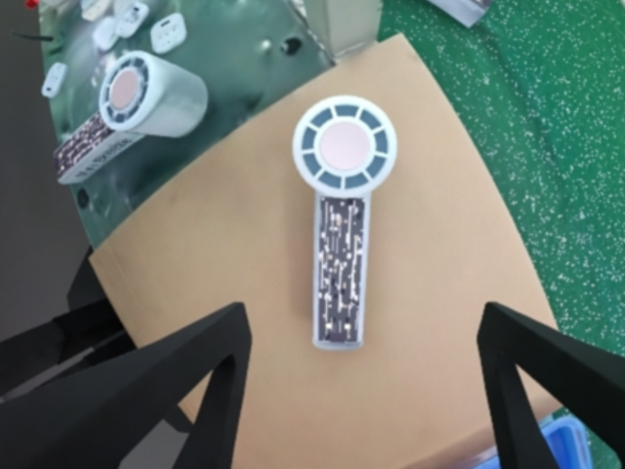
From where the camera sits, does the end plate located at (51, 79) lie nearer than the white handheld fan located at (351, 144)? (Y/N) Answer: N
Along the viewing direction, how far away is the surface at (211, 249) in mm? Answer: 241 mm
Say which is nearer to the lens: the surface at (275, 412) or the surface at (333, 123). Answer: the surface at (333, 123)
